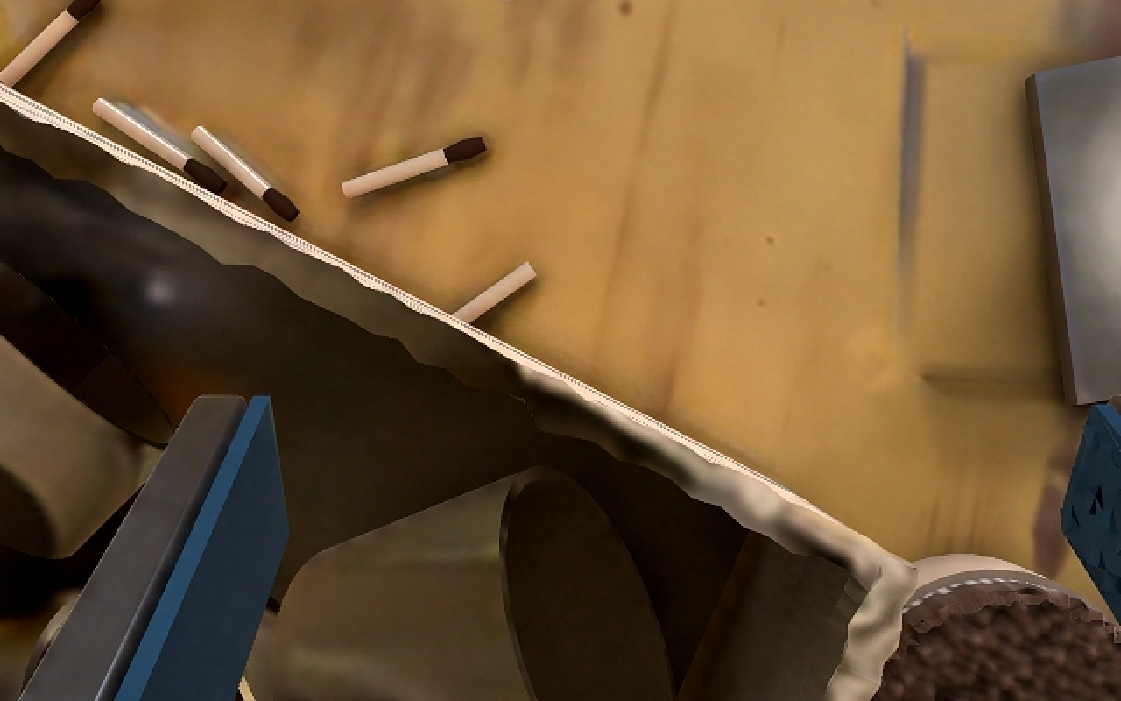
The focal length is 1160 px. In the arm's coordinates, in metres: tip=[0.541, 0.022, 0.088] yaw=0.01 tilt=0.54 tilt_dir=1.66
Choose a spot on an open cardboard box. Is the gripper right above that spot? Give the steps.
Open cardboard box: at (810, 645)
Going straight down, the gripper lands at: (653, 440)
Gap right in the image ≈ 0.034 m
Gap up in the image ≈ -0.044 m
Image right, in the arm's axes = (cos(yaw), sin(yaw)) = (cos(0.01), sin(0.01)) = (1.000, 0.010)
Image up, in the arm's axes = (-sin(yaw), cos(yaw)) = (-0.010, 1.000)
Move = gap right × image right + gap up × image up = 0.034 × (1.000, 0.010) + (-0.044) × (-0.010, 1.000) = (0.034, -0.044) m
New position = tip + move = (0.541, 0.022) + (0.034, -0.044) = (0.575, -0.022) m
Distance to move = √(0.034² + (-0.044)²) = 0.056 m
Lined up (within 0.02 m)? 0.056 ≥ 0.02, so no
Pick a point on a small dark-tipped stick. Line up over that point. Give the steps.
Small dark-tipped stick: at (69, 16)
Going straight down, the gripper lands at: (653, 440)
Gap right in the image ≈ -0.200 m
Gap up in the image ≈ 0.141 m
Image right, in the arm's axes = (cos(yaw), sin(yaw)) = (cos(0.01), sin(0.01)) = (1.000, 0.010)
Image up, in the arm's axes = (-sin(yaw), cos(yaw)) = (-0.010, 1.000)
Move = gap right × image right + gap up × image up = -0.200 × (1.000, 0.010) + 0.141 × (-0.010, 1.000) = (-0.201, 0.139) m
New position = tip + move = (0.541, 0.022) + (-0.201, 0.139) = (0.340, 0.161) m
Distance to move = √((-0.201)² + 0.139²) = 0.244 m
Lined up already (within 0.02 m)? 0.244 ≥ 0.02, so no
